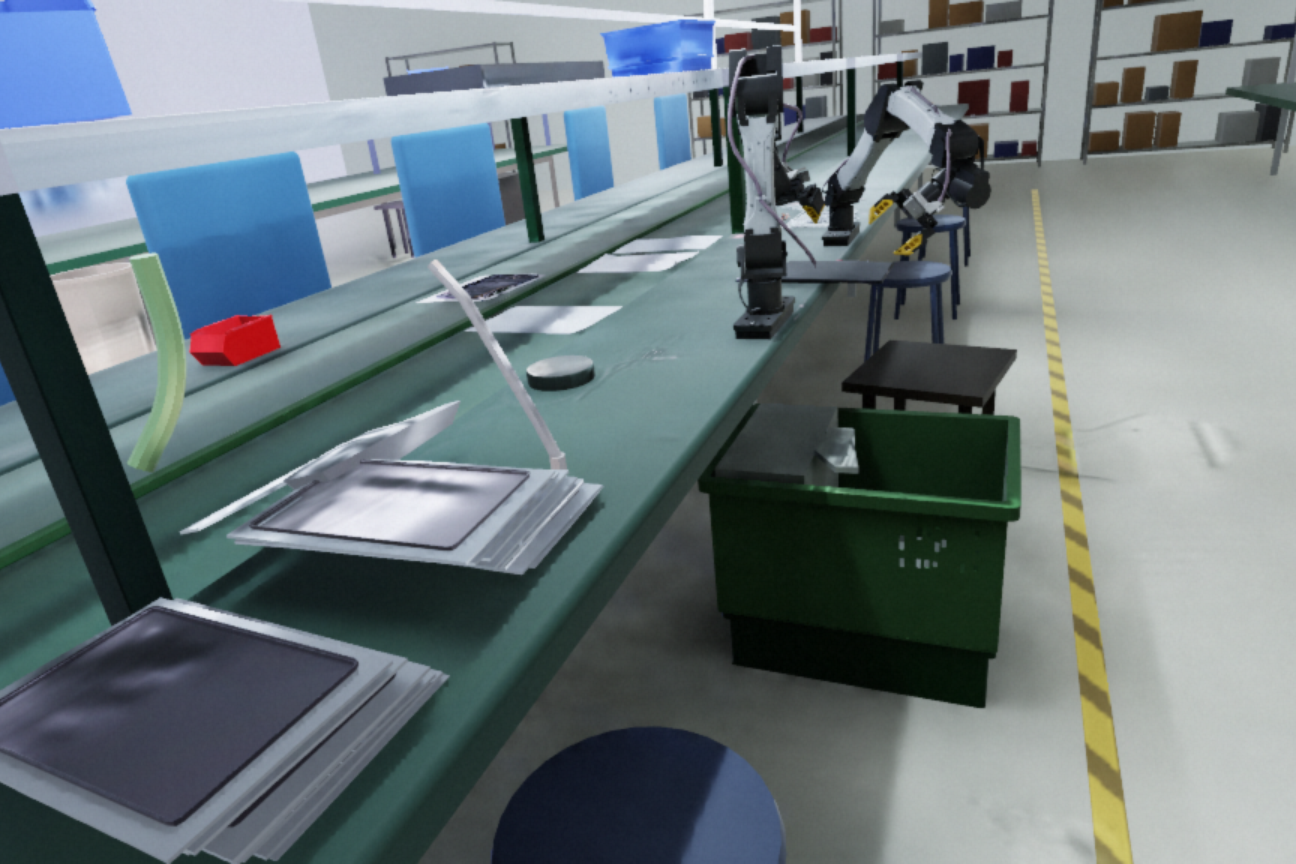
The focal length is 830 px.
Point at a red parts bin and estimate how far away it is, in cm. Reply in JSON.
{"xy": [213, 341], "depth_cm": 166.1}
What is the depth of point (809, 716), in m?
1.592
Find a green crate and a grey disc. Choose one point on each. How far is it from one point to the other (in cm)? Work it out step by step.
Green crate: pixel (807, 528), depth ~ 153.0 cm
Grey disc: pixel (575, 369), depth ~ 132.2 cm
Difference in the image plane ~ 49.8 cm
Depth difference = 153.0 - 132.2 = 20.8 cm
Total distance = sqrt(difference in the image plane**2 + depth difference**2) = sqrt(49.8**2 + 20.8**2) = 54.0 cm
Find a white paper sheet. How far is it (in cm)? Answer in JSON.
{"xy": [534, 320], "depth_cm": 176.9}
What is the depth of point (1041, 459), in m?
2.468
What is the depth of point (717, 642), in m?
1.827
